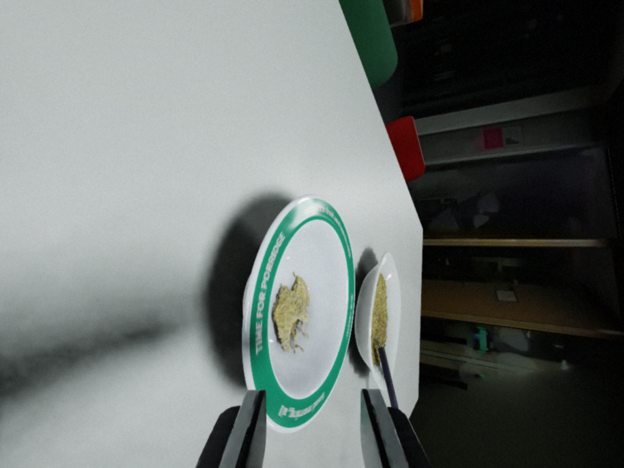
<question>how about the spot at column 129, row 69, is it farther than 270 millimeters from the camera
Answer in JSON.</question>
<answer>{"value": false}</answer>
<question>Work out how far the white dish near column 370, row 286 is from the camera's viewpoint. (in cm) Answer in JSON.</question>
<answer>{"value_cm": 41.0}</answer>
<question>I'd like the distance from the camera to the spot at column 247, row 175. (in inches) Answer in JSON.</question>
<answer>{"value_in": 8.1}</answer>
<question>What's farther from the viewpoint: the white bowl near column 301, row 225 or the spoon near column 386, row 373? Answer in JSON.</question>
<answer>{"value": "spoon"}</answer>
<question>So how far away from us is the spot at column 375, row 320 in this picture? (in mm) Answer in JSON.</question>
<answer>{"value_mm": 433}</answer>
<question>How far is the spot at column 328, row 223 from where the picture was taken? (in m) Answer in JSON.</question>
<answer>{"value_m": 0.224}</answer>
